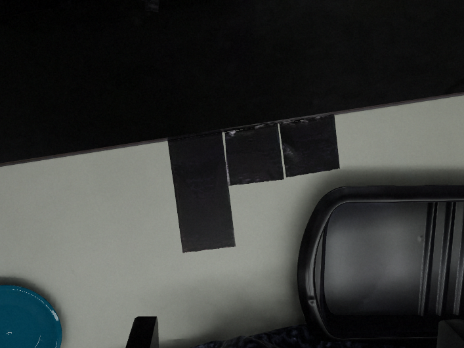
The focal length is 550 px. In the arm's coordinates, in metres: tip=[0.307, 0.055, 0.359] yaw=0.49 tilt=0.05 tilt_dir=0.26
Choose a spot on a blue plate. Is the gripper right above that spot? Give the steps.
Blue plate: at (21, 326)
Spot straight below the gripper: (215, 159)
Error right in the picture ≈ -0.182 m
Error up in the picture ≈ -0.158 m
Picture right, in the arm's axes = (cos(yaw), sin(yaw)) = (cos(0.49), sin(0.49)) = (0.882, 0.471)
Picture up, in the arm's axes = (-sin(yaw), cos(yaw)) = (-0.471, 0.882)
Move = error right × picture right + error up × picture up = -0.182 × (0.882, 0.471) + (-0.158) × (-0.471, 0.882) = (-0.086, -0.225) m
New position = tip + move = (0.307, 0.055) + (-0.086, -0.225) = (0.221, -0.170) m
Distance to move = √((-0.086)² + (-0.225)²) = 0.241 m
Lined up (within 0.02 m)? 0.241 ≥ 0.02, so no
